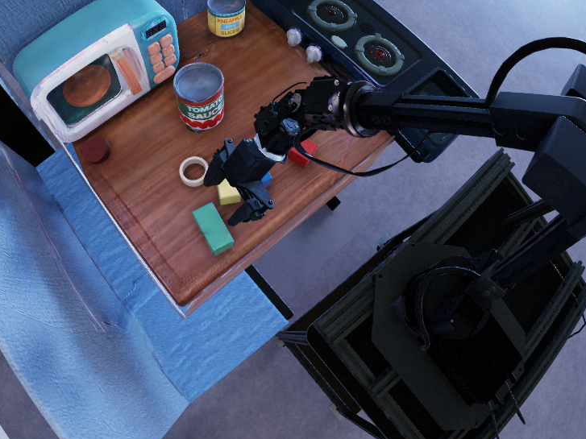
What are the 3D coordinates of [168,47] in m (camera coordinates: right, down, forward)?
(-0.175, -0.247, 0.504)

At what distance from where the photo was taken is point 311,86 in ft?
1.061

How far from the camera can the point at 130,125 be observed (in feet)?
1.798

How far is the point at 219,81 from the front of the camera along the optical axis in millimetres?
510

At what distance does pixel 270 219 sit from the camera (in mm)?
542

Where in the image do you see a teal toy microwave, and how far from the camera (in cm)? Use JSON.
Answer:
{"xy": [101, 50], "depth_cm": 41.6}

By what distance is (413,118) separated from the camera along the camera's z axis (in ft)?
0.922

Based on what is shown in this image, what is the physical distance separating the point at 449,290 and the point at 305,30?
1.511 feet

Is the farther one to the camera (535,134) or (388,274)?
(388,274)

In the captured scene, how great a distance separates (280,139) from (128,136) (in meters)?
0.279

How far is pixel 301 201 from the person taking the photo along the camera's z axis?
557 millimetres

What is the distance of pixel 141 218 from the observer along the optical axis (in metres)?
0.512

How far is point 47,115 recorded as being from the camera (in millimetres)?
429

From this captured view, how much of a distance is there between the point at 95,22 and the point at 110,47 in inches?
1.90

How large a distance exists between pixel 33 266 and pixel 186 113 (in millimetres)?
324

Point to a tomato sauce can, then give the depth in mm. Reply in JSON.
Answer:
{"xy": [195, 94], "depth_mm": 500}

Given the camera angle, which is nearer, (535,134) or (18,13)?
(535,134)

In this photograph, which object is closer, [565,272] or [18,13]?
[18,13]

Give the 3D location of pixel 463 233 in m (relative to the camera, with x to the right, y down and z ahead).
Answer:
(0.289, 0.023, 0.622)
